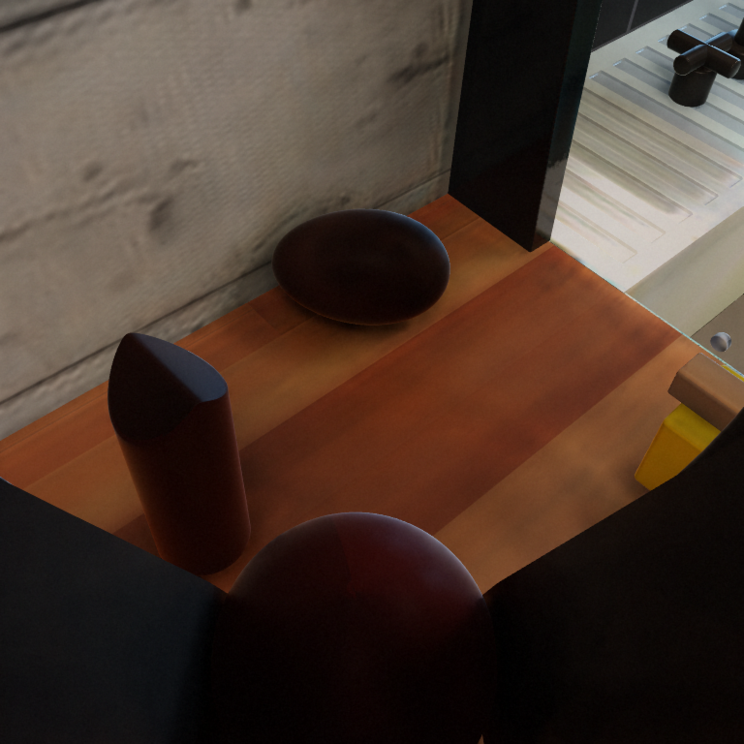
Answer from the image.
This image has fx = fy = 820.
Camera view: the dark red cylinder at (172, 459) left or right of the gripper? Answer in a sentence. In the photo, the dark red cylinder at (172, 459) is found to the left of the gripper.
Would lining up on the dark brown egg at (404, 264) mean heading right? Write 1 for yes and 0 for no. 1
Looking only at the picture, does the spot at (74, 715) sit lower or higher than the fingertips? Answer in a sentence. In the picture, the spot at (74, 715) appears lower than the fingertips.
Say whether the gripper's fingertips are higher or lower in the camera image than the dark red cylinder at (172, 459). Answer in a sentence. The gripper's fingertips are lower in the camera image.
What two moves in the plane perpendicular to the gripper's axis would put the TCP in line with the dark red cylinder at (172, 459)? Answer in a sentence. To line the gripper up with the dark red cylinder at (172, 459) in its own frame, it should move 4.1 centimetres left and 1.6 centimetres down.
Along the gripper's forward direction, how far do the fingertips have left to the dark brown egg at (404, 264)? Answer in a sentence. Along the gripper's pointing direction, the dark brown egg at (404, 264) lies ahead of the fingertips by 17.0 centimetres.
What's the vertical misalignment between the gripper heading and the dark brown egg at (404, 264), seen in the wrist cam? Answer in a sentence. To bring the jaws onto the dark brown egg at (404, 264) vertically in the wrist view, the gripper should travel 0.5 centimetres up.
